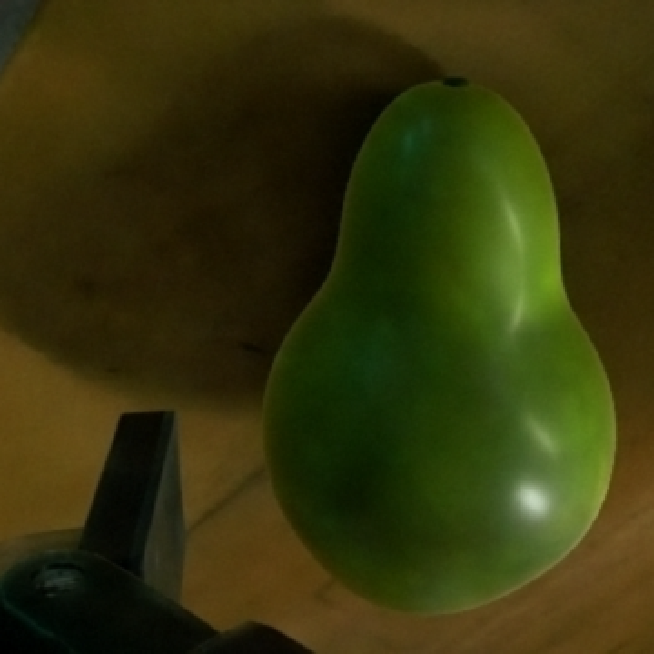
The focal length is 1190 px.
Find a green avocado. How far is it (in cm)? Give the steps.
Pixel: (473, 398)
Edges: (358, 152), (488, 602)
Apparent size = √((488 - 358)² + (602 - 152)²) = 468 px
Physical size ≈ 8.0 cm
Depth = focal length × physical size / apparent size = 1190 × 8.0 / 468 = 20.3 cm
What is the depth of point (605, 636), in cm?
31.0
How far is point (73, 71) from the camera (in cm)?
20.7
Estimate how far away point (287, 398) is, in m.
0.20
